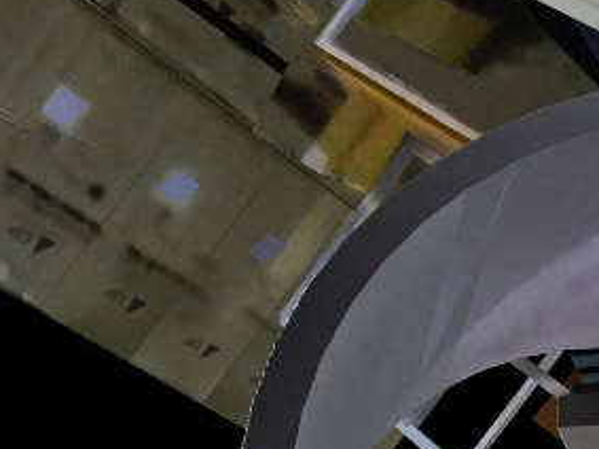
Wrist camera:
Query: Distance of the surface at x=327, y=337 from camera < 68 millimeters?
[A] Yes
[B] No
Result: B
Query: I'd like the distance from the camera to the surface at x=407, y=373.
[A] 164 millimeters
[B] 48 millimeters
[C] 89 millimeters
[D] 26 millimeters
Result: A
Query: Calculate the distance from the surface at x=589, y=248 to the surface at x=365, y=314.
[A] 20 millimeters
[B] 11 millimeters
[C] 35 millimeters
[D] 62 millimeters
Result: C
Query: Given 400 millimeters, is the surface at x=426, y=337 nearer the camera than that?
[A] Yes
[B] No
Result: A
